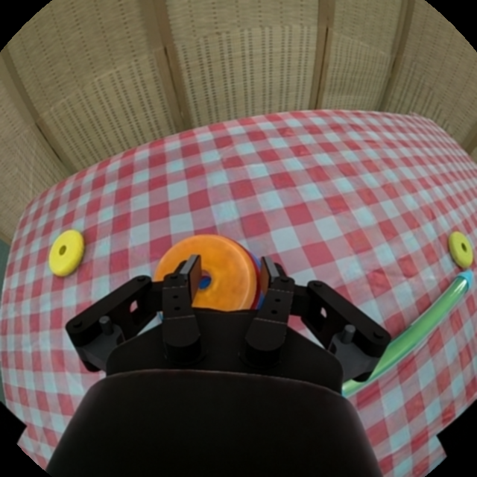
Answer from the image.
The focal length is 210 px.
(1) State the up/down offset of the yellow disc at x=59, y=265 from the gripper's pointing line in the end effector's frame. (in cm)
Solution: Approximately 3.3 centimeters down.
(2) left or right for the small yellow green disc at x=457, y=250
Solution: Right!
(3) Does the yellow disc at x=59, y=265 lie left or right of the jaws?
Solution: Easy: left.
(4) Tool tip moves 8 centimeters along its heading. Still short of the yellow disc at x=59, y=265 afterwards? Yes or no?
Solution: no
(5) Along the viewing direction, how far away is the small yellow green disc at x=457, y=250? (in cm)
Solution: The small yellow green disc at x=457, y=250 sits about 20.1 centimeters away.
